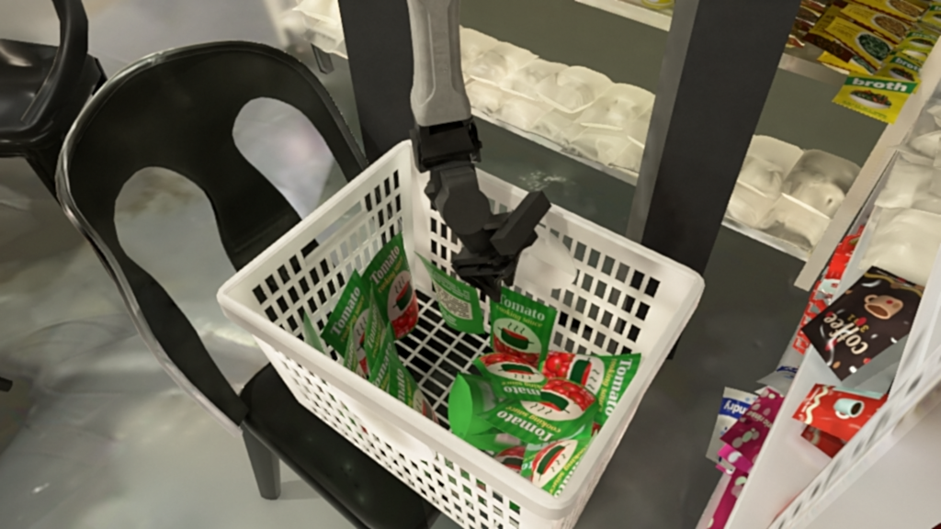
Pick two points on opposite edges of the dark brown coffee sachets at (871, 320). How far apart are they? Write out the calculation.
Actual size: about 9.2 cm
Edges: (845, 291), (892, 344)
Apparent size = sqrt((892 - 845)^2 + (344 - 291)^2) = 71 px
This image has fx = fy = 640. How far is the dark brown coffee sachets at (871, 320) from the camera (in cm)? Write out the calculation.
Depth = focal length * actual size / apparent size = 640 * 9.2 / 71 = 82.9 cm
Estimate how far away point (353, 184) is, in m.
0.876
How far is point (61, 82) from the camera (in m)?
1.722
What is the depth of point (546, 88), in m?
1.875
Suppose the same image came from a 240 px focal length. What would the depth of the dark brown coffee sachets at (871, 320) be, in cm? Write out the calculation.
Depth = focal length * actual size / apparent size = 240 * 9.2 / 71 = 31.1 cm
